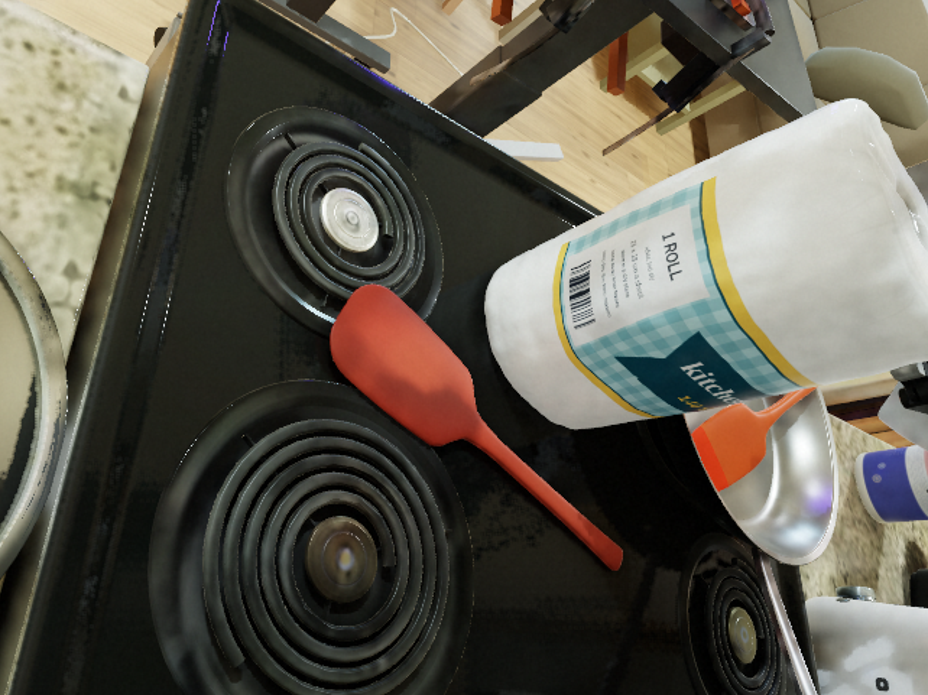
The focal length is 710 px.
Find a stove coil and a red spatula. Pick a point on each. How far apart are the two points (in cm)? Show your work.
Stove coil: at (428, 539), depth ≈ 46.5 cm
Red spatula: at (383, 351), depth ≈ 48.8 cm
Gap across the image ≈ 12.6 cm
Depth gap = 48.8 − 46.5 = 2.3 cm
Distance = √(gap across the image² + depth gap²) = √(12.6² + 2.3²) = 12.8 cm
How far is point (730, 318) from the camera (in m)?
0.423
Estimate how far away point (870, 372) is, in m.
0.423
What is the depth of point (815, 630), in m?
0.776
